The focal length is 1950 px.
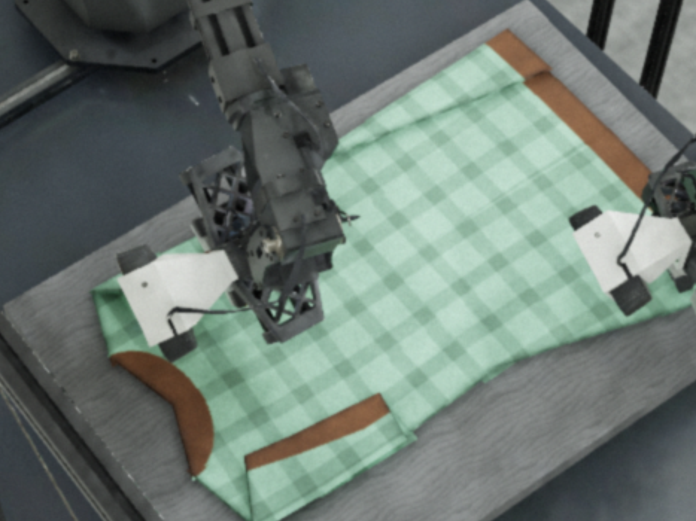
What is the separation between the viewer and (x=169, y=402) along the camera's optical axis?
5.066ft

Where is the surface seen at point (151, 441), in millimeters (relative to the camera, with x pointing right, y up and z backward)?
(-154, -142, -1530)

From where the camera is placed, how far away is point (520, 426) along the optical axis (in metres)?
1.545

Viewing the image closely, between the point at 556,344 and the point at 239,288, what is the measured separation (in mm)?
282

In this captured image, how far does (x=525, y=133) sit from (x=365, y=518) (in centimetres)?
38.5

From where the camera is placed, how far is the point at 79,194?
68.80 inches

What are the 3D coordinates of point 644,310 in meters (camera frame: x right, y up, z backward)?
(0.241, -0.040, -1.597)

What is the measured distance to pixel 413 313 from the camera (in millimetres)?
1590

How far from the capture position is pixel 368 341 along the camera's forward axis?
1575mm

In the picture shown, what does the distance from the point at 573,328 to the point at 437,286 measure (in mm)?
115

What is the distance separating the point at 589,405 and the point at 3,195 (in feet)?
1.846

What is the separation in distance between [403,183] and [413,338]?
5.90 inches

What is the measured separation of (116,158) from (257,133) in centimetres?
42.9

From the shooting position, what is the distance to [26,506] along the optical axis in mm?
1590

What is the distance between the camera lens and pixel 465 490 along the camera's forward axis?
1515 millimetres

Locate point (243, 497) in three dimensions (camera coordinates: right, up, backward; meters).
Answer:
(-0.080, -0.183, -1.502)

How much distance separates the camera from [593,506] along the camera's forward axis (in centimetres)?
160.3

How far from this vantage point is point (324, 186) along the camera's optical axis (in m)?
1.366
